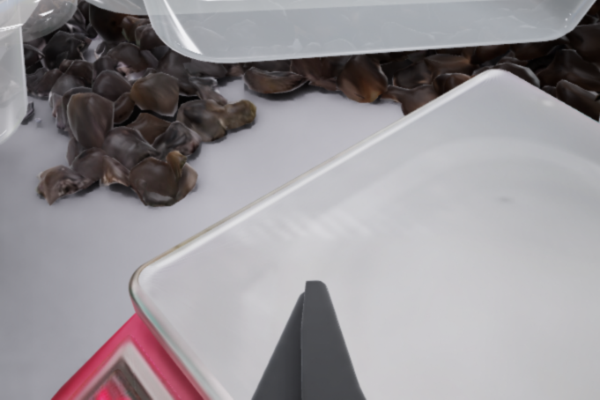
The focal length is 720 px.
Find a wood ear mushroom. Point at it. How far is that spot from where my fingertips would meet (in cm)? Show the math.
Where the fingertips would meet: pixel (313, 308), depth ≈ 13.1 cm
Wood ear mushroom: pixel (107, 178), depth ≈ 45.5 cm
Forward = object depth - fingertip depth = 45.5 - 13.1 = 32.4 cm
Right of the fingertips ≈ -14.2 cm
Down from the fingertips ≈ -2.8 cm
Straight-line distance = sqrt(forward^2 + right^2 + down^2) = sqrt(32.4^2 + (-14.2)^2 + (-2.8)^2) = 35.5 cm
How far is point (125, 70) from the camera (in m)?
0.525
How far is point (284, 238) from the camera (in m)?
0.293
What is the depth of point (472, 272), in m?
0.281
